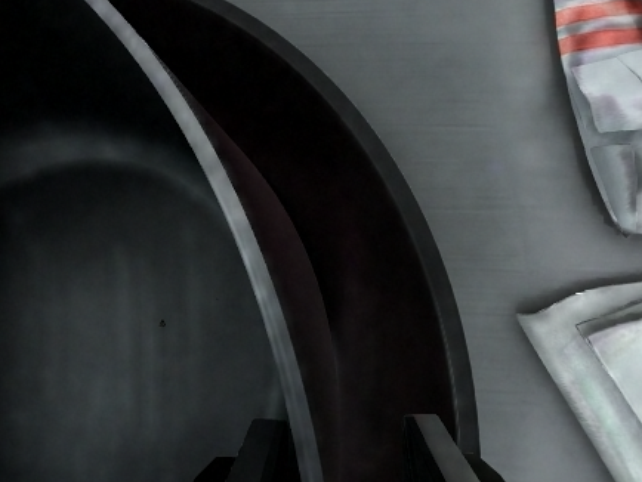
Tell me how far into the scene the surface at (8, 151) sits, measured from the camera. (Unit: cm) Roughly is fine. It's roughly 15 centimetres from the lens.
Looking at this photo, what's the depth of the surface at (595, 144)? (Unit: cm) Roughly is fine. About 13 centimetres from the camera.
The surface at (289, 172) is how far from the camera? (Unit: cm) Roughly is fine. Roughly 14 centimetres.
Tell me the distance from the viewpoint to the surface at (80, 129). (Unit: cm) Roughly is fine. Depth: 14 centimetres.
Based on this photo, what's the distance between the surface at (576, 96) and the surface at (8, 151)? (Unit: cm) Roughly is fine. approx 27 centimetres
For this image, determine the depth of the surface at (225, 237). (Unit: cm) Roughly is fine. The camera is 14 centimetres from the surface at (225, 237).
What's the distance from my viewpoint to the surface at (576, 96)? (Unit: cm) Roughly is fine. 13 centimetres or so.
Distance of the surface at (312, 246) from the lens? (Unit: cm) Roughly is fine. Its depth is about 14 centimetres.
